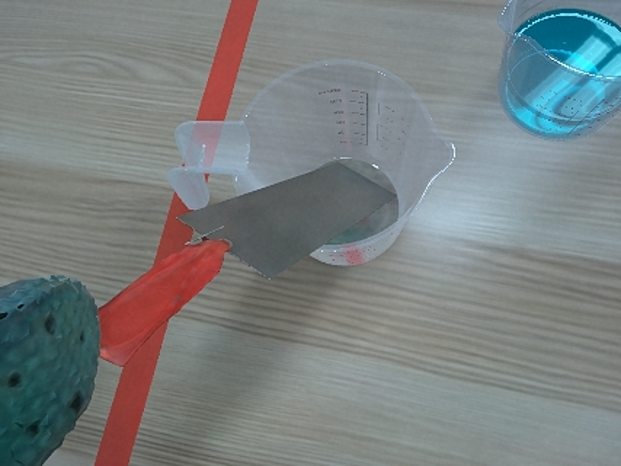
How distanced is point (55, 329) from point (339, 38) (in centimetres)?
31.2

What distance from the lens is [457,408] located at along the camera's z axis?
0.887 feet

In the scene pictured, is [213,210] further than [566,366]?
No

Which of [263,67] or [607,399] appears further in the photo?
[263,67]

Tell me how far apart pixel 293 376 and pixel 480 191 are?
0.157 m

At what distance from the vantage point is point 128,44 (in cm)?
36.6

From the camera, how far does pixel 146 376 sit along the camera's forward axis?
30.0cm

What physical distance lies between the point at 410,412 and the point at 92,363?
224mm

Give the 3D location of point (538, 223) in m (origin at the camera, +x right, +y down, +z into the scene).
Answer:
(0.135, -0.006, 0.290)

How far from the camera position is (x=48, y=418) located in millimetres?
76

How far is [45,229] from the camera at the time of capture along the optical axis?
0.336 metres

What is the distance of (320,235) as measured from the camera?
218 millimetres

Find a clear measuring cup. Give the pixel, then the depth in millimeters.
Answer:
[327,112], 273 millimeters

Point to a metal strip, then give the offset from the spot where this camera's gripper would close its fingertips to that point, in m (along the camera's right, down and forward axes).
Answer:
(287, 230), offset (-0.020, -0.008, 0.121)

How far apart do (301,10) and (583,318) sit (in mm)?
271

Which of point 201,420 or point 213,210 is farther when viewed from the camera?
point 201,420

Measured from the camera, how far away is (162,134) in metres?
0.342

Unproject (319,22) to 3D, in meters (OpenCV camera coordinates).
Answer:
(0.006, -0.147, 0.349)

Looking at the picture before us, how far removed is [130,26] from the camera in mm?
370
